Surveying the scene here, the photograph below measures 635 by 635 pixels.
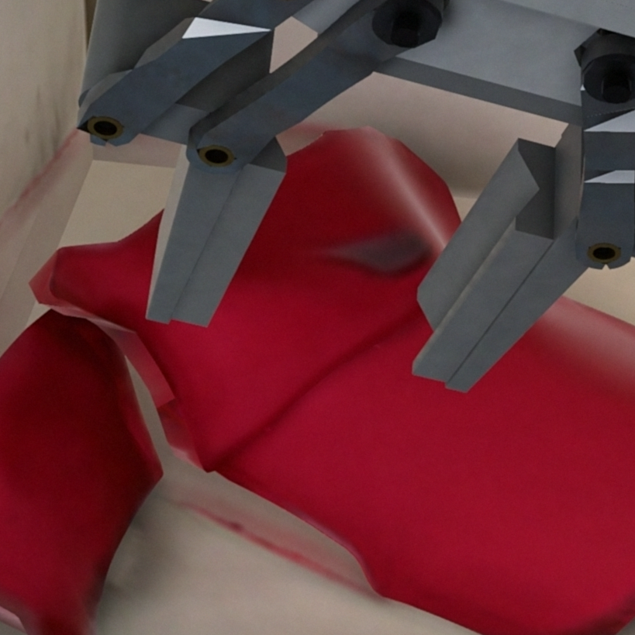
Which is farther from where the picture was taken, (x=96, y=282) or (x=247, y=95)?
(x=96, y=282)

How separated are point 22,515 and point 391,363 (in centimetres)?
11.5

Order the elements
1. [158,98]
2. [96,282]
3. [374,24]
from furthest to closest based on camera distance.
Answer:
1. [96,282]
2. [158,98]
3. [374,24]

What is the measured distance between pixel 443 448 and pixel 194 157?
228mm

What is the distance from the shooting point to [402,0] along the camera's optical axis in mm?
297

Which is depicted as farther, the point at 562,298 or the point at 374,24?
the point at 562,298

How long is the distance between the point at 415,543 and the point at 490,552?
0.021 m

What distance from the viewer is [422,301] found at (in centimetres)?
40.9

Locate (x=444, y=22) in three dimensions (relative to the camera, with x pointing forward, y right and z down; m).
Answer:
(0.308, 0.020, -0.046)

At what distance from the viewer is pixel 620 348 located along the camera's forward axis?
1.940ft

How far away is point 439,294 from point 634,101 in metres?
0.097

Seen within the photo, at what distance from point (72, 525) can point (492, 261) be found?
206 millimetres

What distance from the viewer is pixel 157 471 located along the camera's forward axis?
0.567 metres

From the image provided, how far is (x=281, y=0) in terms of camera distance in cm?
30.0

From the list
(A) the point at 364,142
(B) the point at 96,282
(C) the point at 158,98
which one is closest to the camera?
(C) the point at 158,98

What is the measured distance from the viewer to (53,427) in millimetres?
534

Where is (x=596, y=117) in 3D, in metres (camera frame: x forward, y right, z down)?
(0.319, 0.045, -0.032)

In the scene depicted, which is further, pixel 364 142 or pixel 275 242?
pixel 364 142

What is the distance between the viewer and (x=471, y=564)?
21.11 inches

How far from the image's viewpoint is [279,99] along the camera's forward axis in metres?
0.320

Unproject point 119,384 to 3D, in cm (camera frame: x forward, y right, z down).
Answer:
(55.5, -5.6, 1.9)

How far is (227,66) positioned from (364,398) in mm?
233

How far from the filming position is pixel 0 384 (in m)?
0.528
